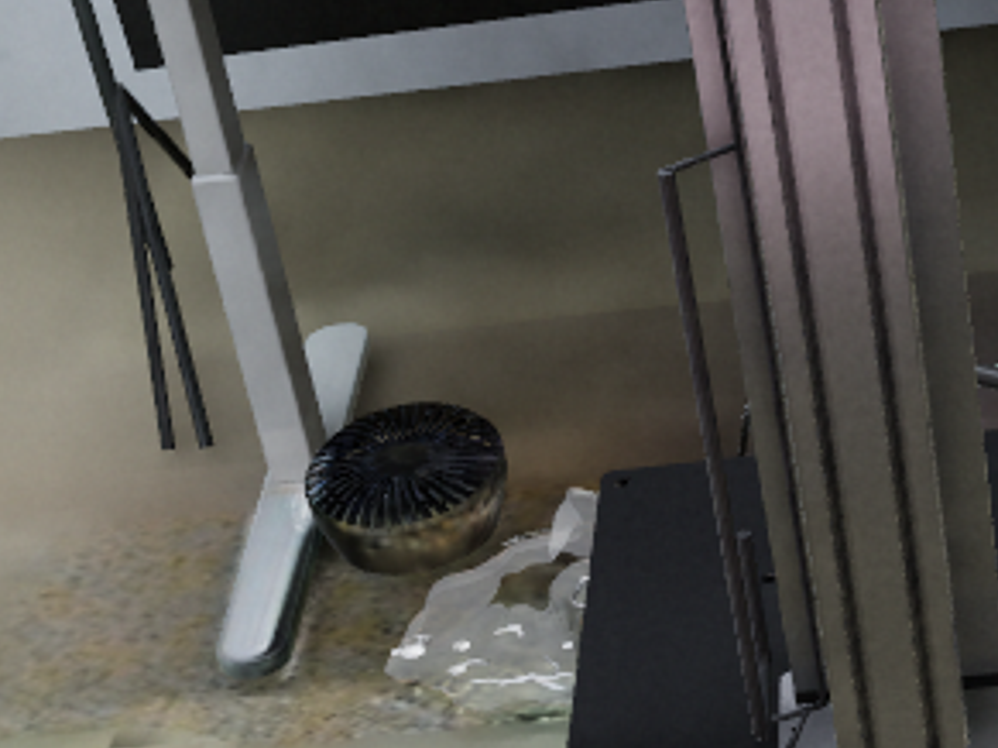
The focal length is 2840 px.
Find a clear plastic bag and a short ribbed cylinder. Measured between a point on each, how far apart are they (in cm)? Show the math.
Clear plastic bag: at (492, 639), depth ≈ 265.7 cm
Short ribbed cylinder: at (454, 512), depth ≈ 282.2 cm
Difference across the image ≈ 13.2 cm
Depth difference = 282.2 - 265.7 = 16.5 cm
Distance = √(difference across the image² + depth difference²) = √(13.2² + 16.5²) = 21.1 cm
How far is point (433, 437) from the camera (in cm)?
289.9
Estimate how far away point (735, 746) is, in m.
1.915
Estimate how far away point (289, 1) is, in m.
3.061
